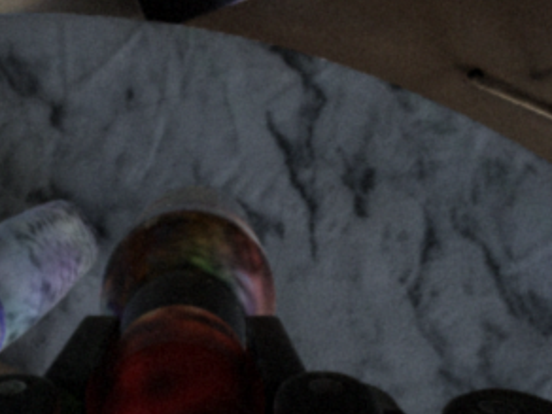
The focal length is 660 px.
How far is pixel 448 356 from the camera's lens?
36.1 centimetres

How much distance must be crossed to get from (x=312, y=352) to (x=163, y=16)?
0.724m

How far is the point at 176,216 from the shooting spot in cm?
17.4

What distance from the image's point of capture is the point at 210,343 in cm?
10.5

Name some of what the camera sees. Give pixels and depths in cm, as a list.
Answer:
- bottle (8,259): 22.5 cm

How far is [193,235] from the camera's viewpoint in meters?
0.166

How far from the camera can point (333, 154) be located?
0.344 m

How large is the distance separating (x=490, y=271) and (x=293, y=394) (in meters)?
0.297

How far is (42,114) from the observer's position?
327mm

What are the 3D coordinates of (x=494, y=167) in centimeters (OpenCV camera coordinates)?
(11.1, -2.1, 35.3)

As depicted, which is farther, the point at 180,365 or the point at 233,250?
the point at 233,250

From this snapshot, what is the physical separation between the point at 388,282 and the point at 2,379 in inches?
11.33

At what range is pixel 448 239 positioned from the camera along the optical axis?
0.354 metres

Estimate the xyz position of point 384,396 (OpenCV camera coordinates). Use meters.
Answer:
(0.015, 0.026, 0.097)

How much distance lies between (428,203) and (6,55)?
23.1 centimetres

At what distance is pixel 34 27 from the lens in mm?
322

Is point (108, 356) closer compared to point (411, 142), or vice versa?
point (108, 356)
